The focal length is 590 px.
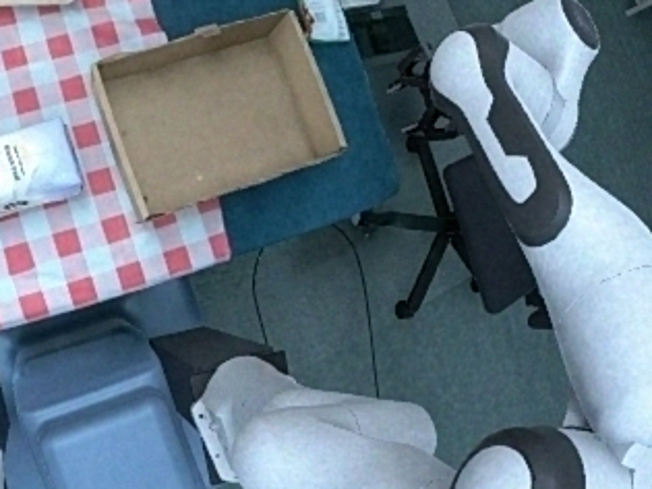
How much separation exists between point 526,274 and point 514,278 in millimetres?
54

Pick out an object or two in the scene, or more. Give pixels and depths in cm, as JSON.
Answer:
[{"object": "cardboard box", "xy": [261, 79], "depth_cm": 102.0}]

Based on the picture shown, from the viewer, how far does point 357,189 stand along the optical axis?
1.102 meters

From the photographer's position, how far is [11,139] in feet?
2.419

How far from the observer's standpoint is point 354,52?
44.17 inches

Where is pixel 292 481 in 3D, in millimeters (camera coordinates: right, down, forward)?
(-22, 248, 586)

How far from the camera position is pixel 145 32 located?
0.927 metres

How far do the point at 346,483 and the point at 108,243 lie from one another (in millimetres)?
551

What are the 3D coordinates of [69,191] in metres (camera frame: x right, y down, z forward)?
(-0.375, -0.072, 0.799)

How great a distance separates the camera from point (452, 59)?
54.2 centimetres

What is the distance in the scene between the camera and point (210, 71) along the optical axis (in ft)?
3.199

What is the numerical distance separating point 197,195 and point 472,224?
0.874m

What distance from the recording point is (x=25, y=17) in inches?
32.60

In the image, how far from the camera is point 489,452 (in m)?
0.377
